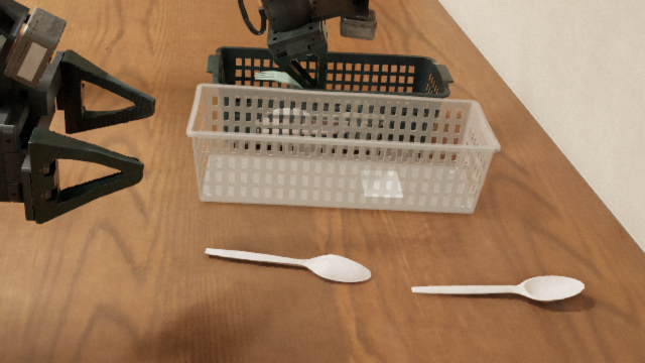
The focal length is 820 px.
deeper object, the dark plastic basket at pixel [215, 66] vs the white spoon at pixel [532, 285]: dark plastic basket
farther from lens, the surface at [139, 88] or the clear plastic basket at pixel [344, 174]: surface at [139, 88]
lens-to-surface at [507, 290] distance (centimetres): 80.0
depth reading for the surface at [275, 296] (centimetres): 78.0
